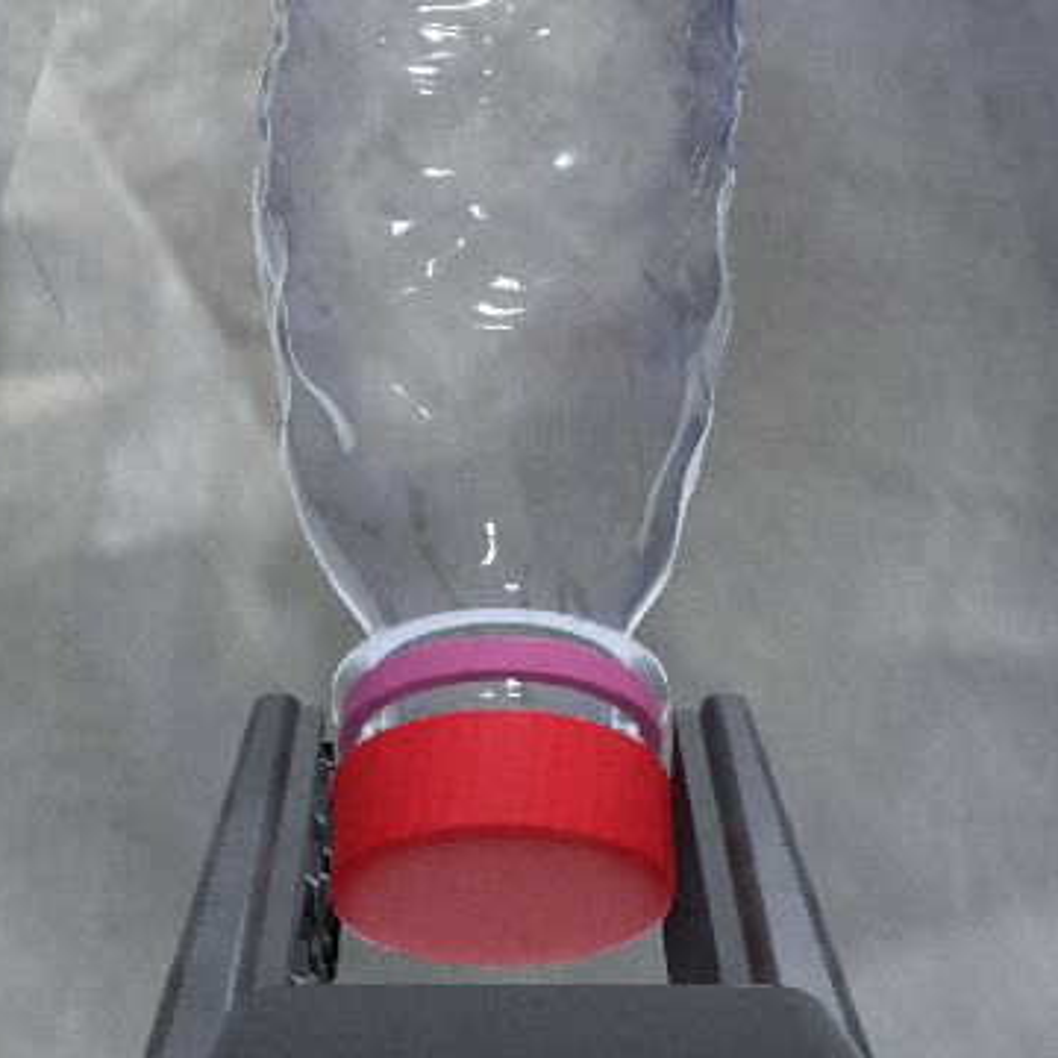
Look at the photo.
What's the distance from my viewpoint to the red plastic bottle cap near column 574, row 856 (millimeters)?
Around 151 millimeters.
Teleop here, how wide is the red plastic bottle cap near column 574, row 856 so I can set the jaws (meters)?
Probably around 0.03 meters.
